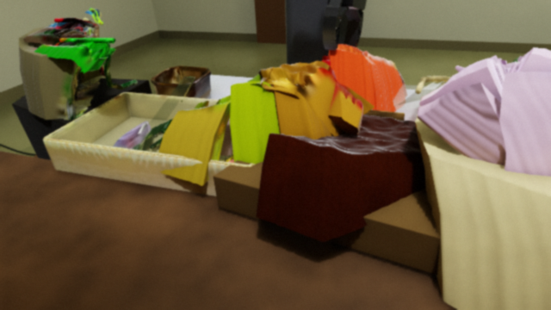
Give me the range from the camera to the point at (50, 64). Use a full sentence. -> The point at (50, 64) sits 621 millimeters from the camera.
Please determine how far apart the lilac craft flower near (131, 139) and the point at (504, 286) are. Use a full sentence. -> The 3D distance between the lilac craft flower near (131, 139) and the point at (504, 286) comes to 567 millimeters.
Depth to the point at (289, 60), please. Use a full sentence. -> The depth of the point at (289, 60) is 1024 millimeters.
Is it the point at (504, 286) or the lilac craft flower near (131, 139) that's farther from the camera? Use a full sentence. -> Comparing the lilac craft flower near (131, 139) and the point at (504, 286), the more distant object is the lilac craft flower near (131, 139).
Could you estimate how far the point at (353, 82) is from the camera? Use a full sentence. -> The distance from the camera to the point at (353, 82) is 674 millimeters.
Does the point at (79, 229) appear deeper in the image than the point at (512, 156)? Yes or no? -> yes
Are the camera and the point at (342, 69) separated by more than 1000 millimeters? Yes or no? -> no
